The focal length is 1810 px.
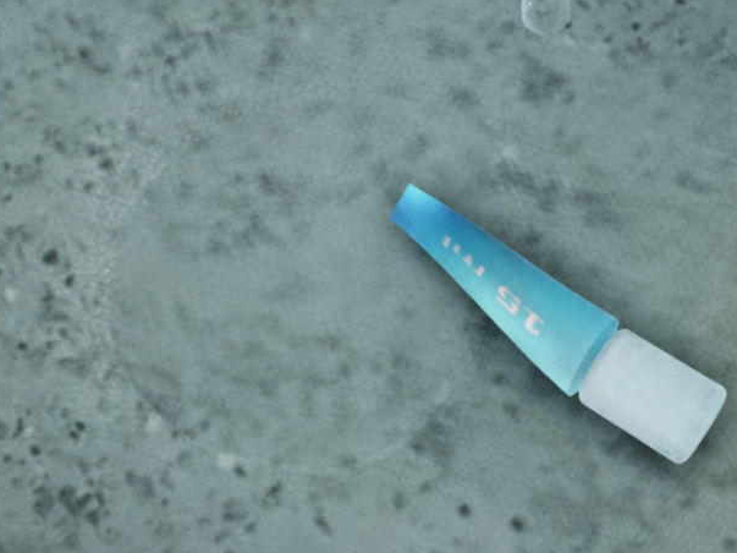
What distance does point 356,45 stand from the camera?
386mm

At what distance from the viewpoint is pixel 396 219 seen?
0.36 m

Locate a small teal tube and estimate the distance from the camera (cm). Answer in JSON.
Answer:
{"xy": [537, 316], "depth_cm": 34.0}

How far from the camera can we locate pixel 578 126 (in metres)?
0.38

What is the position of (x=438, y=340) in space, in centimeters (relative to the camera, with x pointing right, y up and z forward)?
(1.4, -1.3, 36.3)

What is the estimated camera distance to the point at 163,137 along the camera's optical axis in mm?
383

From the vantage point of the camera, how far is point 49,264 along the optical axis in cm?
37.5

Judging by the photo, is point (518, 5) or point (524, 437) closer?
point (524, 437)

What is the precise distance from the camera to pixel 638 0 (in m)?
0.38

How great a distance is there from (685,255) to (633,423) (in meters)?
0.05

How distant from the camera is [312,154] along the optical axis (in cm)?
37.9

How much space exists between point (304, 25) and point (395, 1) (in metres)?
0.02

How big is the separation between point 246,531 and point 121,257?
6.4cm

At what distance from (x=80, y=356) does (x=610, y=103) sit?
4.77 inches

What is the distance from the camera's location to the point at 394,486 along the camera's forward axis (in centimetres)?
35.4

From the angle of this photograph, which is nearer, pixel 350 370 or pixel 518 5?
pixel 350 370

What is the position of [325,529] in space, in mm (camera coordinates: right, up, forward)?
(-8, -49, 352)
